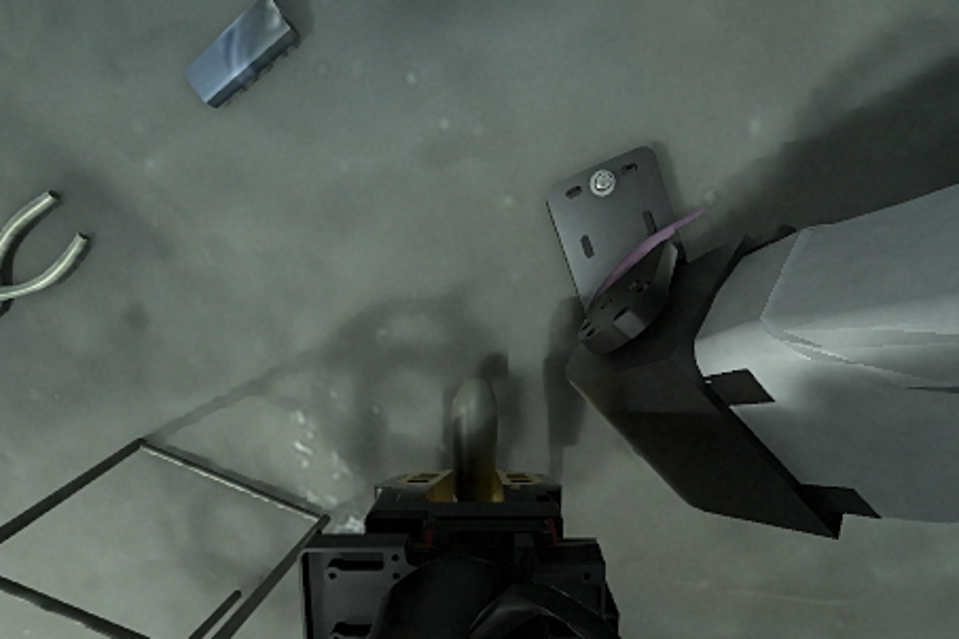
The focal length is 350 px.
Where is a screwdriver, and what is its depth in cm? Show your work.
Location: (471, 415)
Endpoints: (453, 440), (497, 440)
Apparent span = 497 − 453 = 44 px
Actual span ≈ 2.4 cm
Depth = focal length × actual span ÷ apparent span = 350 × 2.4 ÷ 44 = 19.1 cm
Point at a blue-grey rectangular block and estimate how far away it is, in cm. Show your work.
Location: (261, 47)
Endpoints: (199, 97), (285, 10)
Apparent span = √((285 − 199)² + (97 − 10)²) = 122 px
Actual span ≈ 8.2 cm
Depth = focal length × actual span ÷ apparent span = 350 × 8.2 ÷ 122 = 23.5 cm
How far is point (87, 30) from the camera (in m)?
0.248
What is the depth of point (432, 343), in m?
0.263
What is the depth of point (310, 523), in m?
0.310
